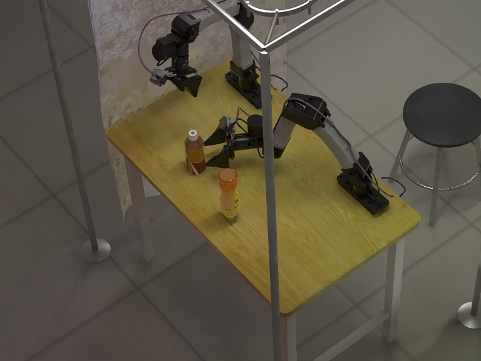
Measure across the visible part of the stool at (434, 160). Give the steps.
Physical span ≈ 53.4 cm
Endpoints: (434, 83), (434, 217)
Span in pixels = 217 − 83 = 134 px
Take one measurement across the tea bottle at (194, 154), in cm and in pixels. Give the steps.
Physical span ≈ 6.6 cm
Endpoints: (185, 155), (204, 154)
Span in pixels = √((204 − 185)² + (155 − 154)²) = 19 px
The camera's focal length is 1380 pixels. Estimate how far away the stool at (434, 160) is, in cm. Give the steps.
Distance = focal length × physical span ÷ span in pixels = 1380 × 53.4 ÷ 134 = 549.9 cm
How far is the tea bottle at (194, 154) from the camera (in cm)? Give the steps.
Distance = focal length × physical span ÷ span in pixels = 1380 × 6.6 ÷ 19 = 479.4 cm
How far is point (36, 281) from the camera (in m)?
5.382
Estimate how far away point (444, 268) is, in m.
5.336
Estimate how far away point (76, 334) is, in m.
5.219
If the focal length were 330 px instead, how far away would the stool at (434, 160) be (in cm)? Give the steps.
Distance = focal length × physical span ÷ span in pixels = 330 × 53.4 ÷ 134 = 131.5 cm
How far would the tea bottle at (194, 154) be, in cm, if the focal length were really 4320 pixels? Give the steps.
Distance = focal length × physical span ÷ span in pixels = 4320 × 6.6 ÷ 19 = 1500.6 cm
